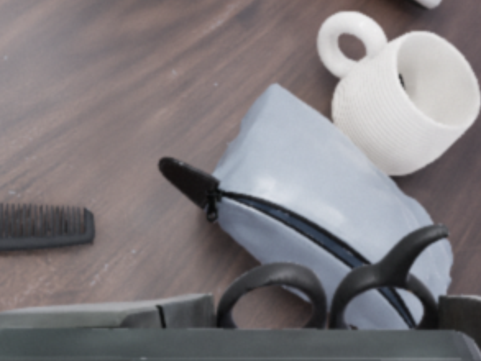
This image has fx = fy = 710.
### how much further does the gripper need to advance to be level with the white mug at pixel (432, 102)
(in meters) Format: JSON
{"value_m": 0.386}

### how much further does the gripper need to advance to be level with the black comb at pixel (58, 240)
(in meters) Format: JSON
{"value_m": 0.208}

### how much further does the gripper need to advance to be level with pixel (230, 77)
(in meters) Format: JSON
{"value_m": 0.339}

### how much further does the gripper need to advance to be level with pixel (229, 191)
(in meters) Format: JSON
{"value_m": 0.204}

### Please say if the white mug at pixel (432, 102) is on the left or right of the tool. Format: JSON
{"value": "right"}

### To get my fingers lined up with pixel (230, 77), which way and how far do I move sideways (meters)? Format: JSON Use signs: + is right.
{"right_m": -0.056}

